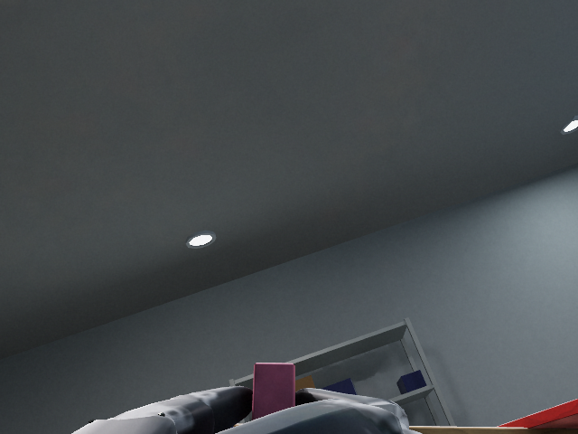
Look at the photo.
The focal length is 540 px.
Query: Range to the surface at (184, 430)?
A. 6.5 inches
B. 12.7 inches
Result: A.
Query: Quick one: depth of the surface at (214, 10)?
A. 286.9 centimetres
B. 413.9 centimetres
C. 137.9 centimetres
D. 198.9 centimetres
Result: D.
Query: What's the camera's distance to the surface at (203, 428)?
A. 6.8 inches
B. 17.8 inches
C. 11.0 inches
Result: A.
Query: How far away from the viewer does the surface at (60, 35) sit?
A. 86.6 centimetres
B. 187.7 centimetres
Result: B.
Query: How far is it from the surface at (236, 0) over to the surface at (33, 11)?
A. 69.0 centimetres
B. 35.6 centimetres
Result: A.
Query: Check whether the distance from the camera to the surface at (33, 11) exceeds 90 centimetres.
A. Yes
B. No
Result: A.
